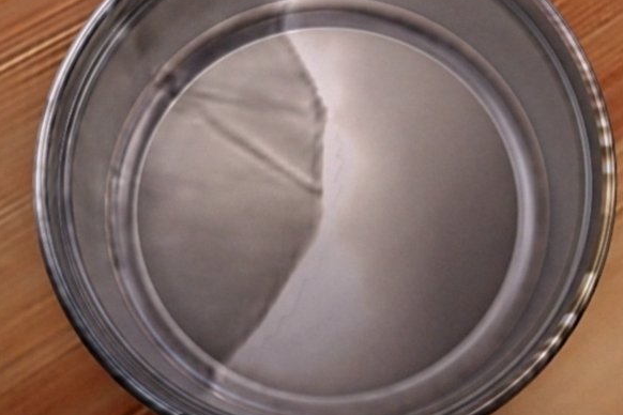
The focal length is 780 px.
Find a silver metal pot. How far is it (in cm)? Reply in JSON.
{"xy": [366, 138], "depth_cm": 16.2}
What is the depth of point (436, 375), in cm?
14.5
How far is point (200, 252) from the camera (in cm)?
15.4
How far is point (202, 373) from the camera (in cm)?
14.5
